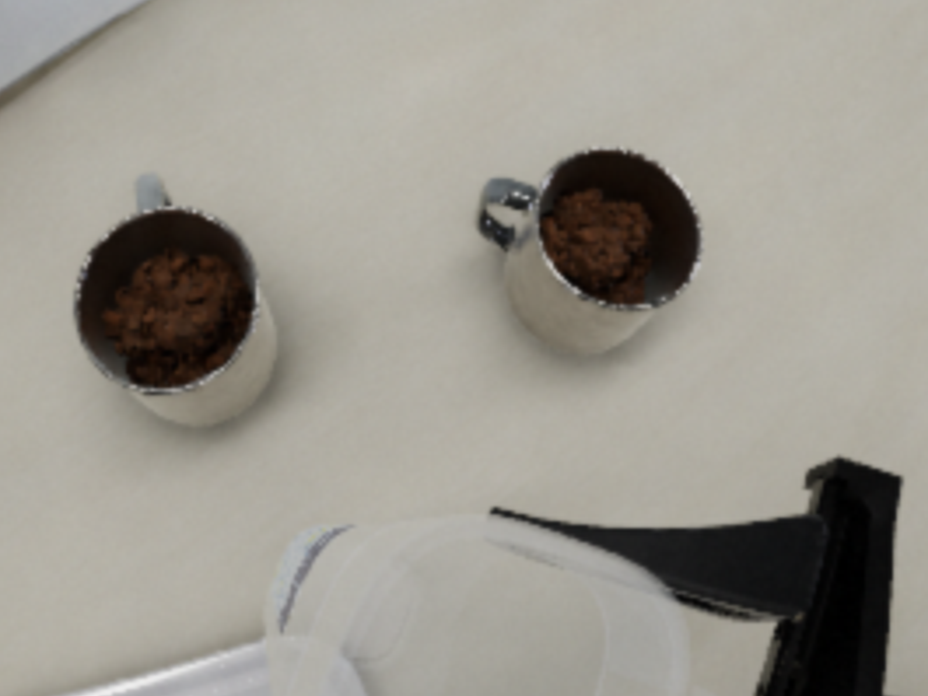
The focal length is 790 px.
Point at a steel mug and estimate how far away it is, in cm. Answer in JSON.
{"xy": [597, 330], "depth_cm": 36.8}
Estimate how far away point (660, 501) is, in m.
0.387
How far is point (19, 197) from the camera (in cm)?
35.9
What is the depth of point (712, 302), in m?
0.440
